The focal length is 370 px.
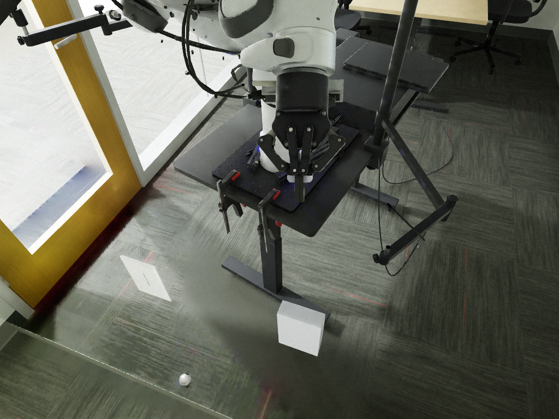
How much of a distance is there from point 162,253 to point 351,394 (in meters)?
1.207

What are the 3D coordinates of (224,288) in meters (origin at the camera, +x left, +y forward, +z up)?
(0.286, 1.889, -0.410)

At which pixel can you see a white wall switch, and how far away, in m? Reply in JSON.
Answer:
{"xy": [142, 278], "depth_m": 0.692}

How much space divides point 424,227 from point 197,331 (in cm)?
128.7

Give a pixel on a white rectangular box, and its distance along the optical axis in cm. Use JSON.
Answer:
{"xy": [298, 330], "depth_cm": 61.1}

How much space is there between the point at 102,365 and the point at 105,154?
3.579 feet

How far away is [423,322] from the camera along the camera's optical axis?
5.745 feet

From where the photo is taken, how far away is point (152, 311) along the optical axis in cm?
181.0

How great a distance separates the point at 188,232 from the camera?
2.145 meters

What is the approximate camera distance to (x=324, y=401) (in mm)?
1525

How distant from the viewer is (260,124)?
4.408ft

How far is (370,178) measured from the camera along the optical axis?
243.2 centimetres

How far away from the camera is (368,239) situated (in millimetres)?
2088

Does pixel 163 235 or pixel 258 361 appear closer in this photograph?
pixel 258 361

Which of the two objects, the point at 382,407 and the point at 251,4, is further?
the point at 382,407

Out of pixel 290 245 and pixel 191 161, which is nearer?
pixel 191 161

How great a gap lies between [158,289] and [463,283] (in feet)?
5.541

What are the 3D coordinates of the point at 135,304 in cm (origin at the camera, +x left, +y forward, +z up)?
(72.2, 183.8, -47.5)

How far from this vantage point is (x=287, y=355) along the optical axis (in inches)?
65.07
